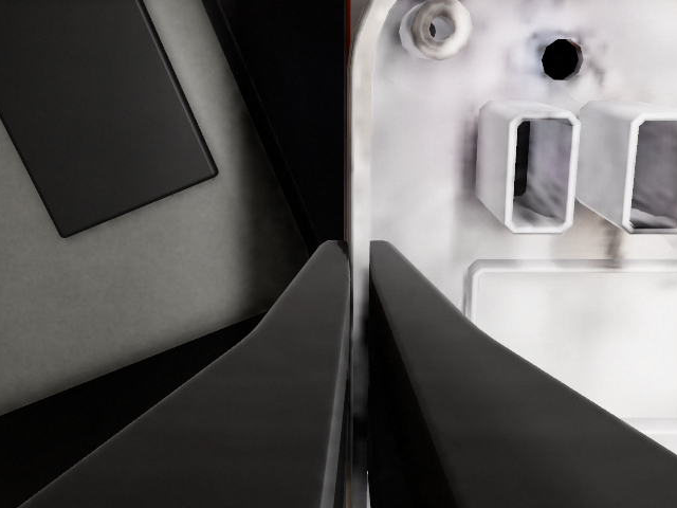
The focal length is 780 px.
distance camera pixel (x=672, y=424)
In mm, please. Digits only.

112

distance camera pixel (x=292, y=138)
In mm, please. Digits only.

861

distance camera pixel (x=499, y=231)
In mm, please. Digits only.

107

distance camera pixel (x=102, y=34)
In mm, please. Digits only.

628

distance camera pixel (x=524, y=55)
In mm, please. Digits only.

101

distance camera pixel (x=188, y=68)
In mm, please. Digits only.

646

